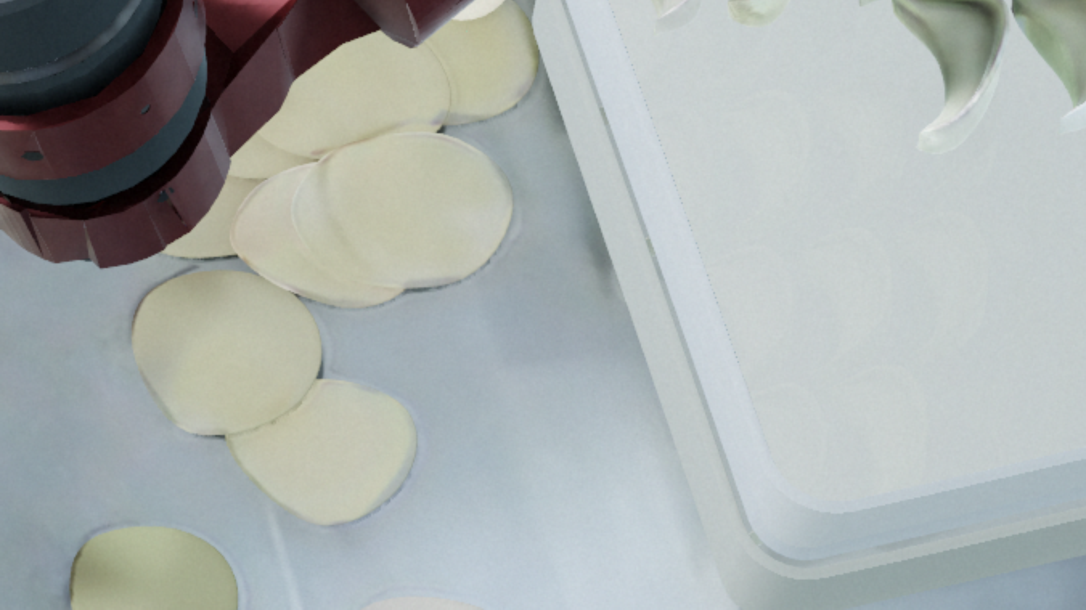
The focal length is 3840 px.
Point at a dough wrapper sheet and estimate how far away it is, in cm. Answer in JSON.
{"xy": [286, 254], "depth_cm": 133.9}
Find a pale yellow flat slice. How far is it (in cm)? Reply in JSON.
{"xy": [371, 431], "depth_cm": 130.6}
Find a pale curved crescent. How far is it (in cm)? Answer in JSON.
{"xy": [969, 26], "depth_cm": 136.3}
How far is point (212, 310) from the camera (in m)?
1.32
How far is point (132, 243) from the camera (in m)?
0.94
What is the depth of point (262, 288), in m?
1.33
